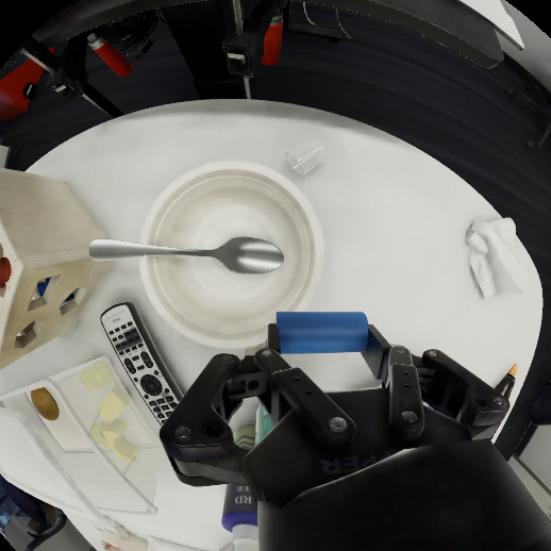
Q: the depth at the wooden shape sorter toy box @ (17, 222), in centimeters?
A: I'd say 12.8 centimeters.
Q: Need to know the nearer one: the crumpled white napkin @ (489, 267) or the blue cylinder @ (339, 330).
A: The blue cylinder, by the look of it.
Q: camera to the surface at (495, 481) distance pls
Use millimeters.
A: Roughly 23 millimeters from the viewpoint.
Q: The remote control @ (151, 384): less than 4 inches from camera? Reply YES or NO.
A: NO
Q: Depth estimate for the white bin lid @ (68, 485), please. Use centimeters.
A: About 16.6 centimeters.
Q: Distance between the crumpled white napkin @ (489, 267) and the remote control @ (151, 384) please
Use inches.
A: Straight line: 17.8 inches.
